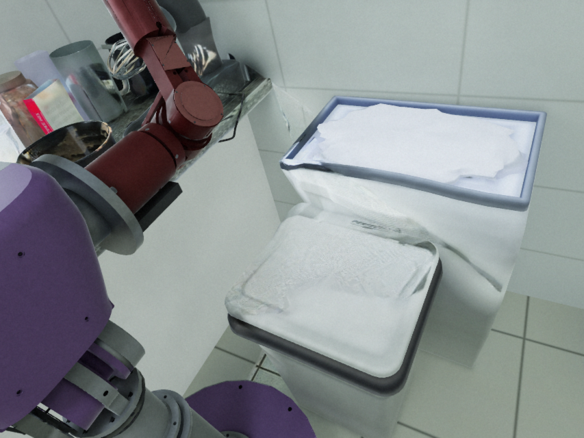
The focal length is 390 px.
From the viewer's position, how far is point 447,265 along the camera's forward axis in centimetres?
105.2

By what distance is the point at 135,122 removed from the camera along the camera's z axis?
4.224 ft

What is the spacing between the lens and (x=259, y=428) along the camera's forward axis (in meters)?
1.114

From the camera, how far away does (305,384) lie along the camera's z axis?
1.186 meters

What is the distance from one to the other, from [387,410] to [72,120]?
4.203ft

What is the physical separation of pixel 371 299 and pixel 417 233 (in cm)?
24.7

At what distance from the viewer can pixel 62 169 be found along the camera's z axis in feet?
1.582

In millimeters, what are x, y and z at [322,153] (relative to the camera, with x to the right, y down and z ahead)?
(90, -191, 1126)

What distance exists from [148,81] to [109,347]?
1.233 meters

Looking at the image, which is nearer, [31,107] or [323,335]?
[323,335]

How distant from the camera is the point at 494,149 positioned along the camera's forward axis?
3.080ft

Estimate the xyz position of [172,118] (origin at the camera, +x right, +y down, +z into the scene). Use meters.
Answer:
(-0.185, -0.155, 0.605)

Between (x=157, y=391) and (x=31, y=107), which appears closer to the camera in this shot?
(x=157, y=391)

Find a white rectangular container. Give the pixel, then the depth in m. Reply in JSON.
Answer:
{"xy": [443, 154], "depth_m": 0.958}

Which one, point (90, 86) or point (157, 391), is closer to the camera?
point (157, 391)

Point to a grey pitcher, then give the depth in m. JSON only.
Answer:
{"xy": [81, 72], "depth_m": 1.298}

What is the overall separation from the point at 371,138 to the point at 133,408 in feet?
2.789

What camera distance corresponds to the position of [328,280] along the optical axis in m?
0.960

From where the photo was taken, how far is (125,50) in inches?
54.34

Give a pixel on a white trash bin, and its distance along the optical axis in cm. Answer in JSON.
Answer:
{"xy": [322, 298], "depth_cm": 92.4}
